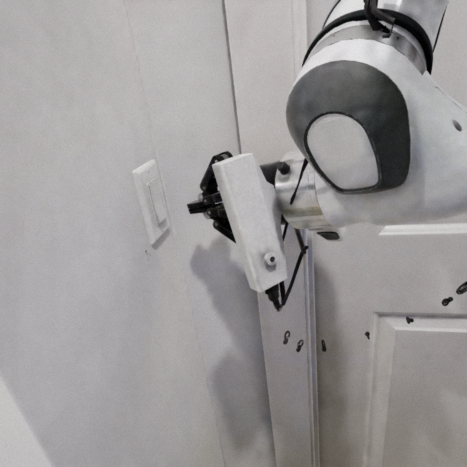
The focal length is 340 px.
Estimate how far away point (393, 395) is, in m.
0.80
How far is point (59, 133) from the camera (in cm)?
32.9
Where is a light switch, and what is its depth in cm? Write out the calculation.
Position in the image: (154, 186)
Edge pixels: (152, 181), (162, 220)
Size in the image = sqrt((162 - 152)**2 + (220 - 181)**2) = 40 px
Real size ~ 6.2 cm
Distance from the camera = focal length * real size / size in the image = 340 * 6.2 / 40 = 52.7 cm
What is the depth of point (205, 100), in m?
0.49
